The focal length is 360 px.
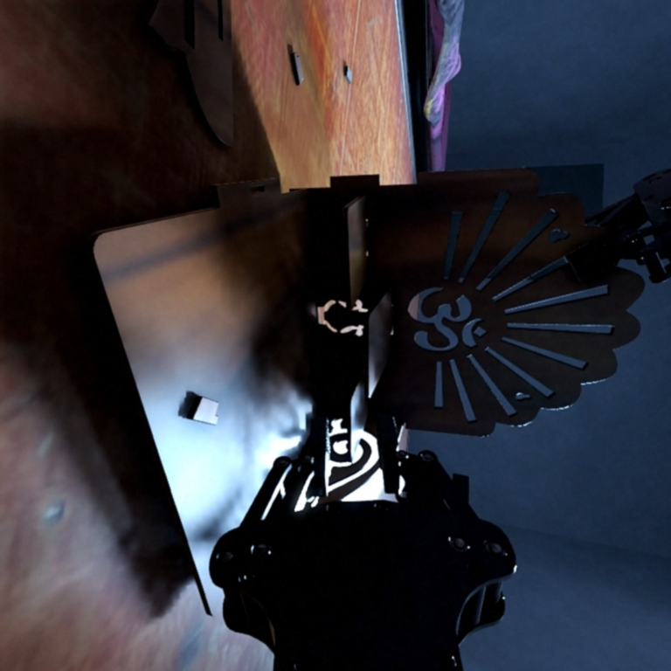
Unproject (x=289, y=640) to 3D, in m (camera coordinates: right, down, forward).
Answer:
(-0.011, 0.075, 0.087)

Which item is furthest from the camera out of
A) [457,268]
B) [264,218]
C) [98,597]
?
[457,268]

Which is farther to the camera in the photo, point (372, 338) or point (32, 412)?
point (372, 338)

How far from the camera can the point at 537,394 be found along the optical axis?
0.26 metres

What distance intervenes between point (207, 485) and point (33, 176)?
12.7cm

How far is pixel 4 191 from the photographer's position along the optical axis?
9.0 cm

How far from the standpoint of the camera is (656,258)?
6.71 inches

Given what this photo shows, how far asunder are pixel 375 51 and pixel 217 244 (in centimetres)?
48.6

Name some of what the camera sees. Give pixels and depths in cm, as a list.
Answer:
- wooden stand [204, 293]: 14.2 cm
- flat brown panel [355, 265]: 20.5 cm
- small notched block [206, 406]: 14.5 cm
- quilt [440, 19]: 72.4 cm
- loose carved side panel [201, 55]: 14.9 cm
- thin dark panel [379, 347]: 23.4 cm

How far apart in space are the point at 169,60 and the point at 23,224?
0.09 meters

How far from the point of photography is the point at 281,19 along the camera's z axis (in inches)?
8.72

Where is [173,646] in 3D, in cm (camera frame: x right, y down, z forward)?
(-7.6, 14.5, 16.6)

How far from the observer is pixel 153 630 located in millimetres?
153

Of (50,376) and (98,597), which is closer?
(50,376)

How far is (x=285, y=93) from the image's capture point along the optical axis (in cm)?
23.4

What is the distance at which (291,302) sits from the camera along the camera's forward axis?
0.23 metres

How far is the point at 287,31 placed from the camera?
231mm
